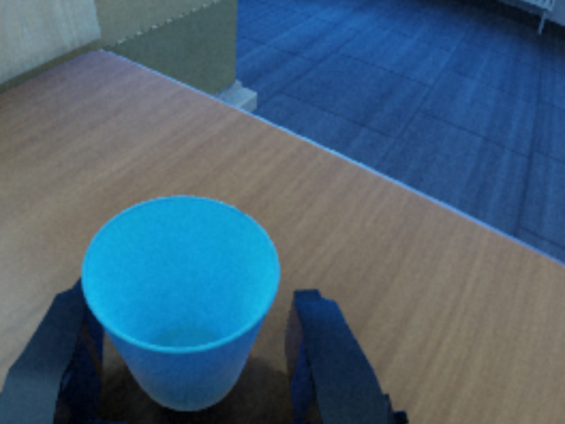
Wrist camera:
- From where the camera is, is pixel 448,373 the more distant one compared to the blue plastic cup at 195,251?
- yes
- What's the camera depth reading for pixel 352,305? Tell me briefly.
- 160mm.
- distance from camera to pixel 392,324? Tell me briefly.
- About 155mm from the camera.
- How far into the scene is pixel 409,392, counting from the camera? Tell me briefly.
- Close to 137mm.
